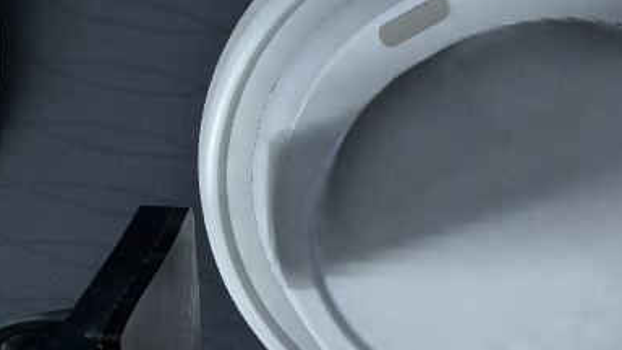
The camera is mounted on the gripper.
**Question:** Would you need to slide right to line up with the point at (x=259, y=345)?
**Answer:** no

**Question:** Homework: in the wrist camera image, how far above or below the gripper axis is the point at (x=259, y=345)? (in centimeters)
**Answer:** down: 3 centimetres

